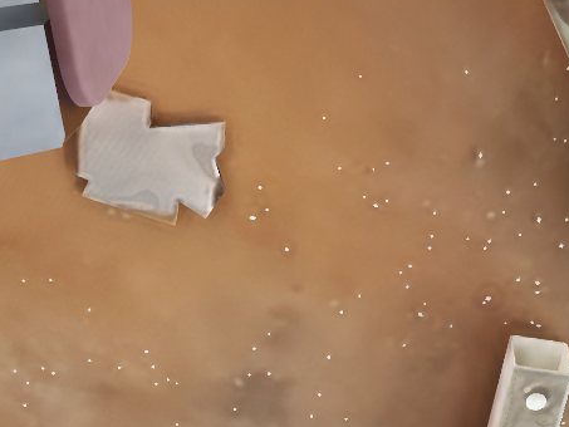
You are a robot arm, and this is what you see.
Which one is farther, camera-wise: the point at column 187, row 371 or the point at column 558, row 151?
point at column 187, row 371
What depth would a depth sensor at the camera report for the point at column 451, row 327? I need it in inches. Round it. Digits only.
16
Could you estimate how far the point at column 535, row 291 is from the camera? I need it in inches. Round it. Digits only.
15
